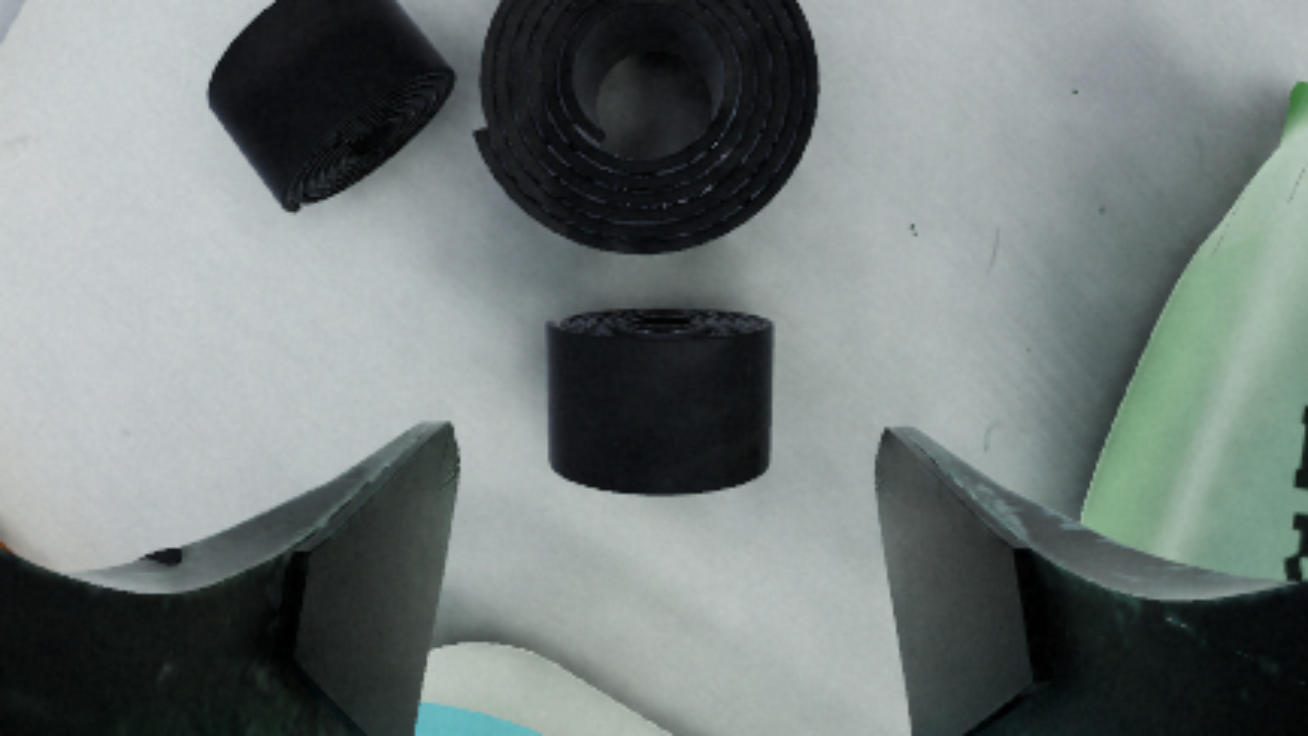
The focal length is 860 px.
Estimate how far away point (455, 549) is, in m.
0.294
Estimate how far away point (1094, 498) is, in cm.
26.8
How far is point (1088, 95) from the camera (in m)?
0.264
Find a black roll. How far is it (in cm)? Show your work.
Location: (694, 413)
Opposite edges: (548, 402), (771, 402)
Size in the image = 771 - 548 = 223 px
Physical size ~ 6.2 cm
Distance = focal length * physical size / size in the image = 860 * 6.2 / 223 = 23.9 cm
